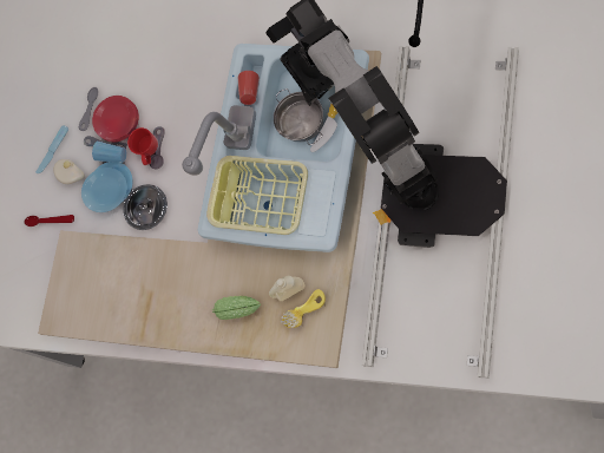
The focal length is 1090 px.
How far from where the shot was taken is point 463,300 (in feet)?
6.562

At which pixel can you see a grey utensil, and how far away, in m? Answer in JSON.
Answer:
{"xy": [157, 164], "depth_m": 2.243}

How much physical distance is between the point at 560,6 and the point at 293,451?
130.3 centimetres

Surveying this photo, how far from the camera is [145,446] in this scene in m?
2.874

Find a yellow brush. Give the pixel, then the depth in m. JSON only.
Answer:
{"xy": [290, 321], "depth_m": 2.045}

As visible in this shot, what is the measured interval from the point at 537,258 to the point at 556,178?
0.156 meters

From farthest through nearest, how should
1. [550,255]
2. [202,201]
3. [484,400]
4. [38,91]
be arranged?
[484,400] > [38,91] > [202,201] > [550,255]

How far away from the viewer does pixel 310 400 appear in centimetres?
278.6

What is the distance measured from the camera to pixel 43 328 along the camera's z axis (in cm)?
220.4

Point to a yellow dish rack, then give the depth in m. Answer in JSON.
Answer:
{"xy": [222, 217], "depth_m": 2.067}

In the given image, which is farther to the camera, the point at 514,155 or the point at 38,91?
the point at 38,91

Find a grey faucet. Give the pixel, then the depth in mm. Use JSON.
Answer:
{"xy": [245, 117], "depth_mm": 2089}

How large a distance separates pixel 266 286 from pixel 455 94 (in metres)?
0.520

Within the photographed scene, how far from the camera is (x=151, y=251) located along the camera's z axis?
2.183 meters

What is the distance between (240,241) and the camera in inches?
80.64

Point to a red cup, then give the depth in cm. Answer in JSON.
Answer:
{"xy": [247, 80], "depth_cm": 209.8}

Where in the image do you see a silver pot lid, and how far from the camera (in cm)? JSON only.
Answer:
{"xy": [145, 208], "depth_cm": 221.5}

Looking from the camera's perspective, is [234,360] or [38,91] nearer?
[234,360]

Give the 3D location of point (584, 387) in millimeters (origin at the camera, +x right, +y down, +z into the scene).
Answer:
(492, 281, 1902)

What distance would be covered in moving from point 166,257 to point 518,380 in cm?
72.5

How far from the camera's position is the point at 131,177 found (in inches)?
88.29

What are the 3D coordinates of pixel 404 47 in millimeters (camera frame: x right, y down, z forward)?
(201, -352, 2149)

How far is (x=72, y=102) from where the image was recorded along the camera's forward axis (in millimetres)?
2341
